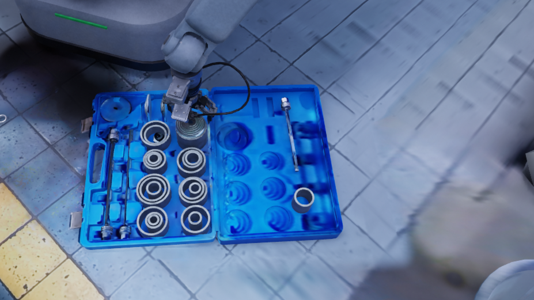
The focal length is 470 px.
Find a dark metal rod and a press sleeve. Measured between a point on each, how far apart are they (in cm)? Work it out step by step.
Dark metal rod: pixel (131, 139), depth ~ 137.8 cm
Press sleeve: pixel (144, 234), depth ~ 120.8 cm
Offset across the image ~ 25.3 cm
Depth offset = 137.8 - 120.8 = 17.0 cm
Straight-line distance = sqrt(offset across the image**2 + depth offset**2) = sqrt(25.3**2 + 17.0**2) = 30.5 cm
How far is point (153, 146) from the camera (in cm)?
134.4
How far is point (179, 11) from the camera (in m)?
1.36
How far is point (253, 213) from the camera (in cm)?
130.1
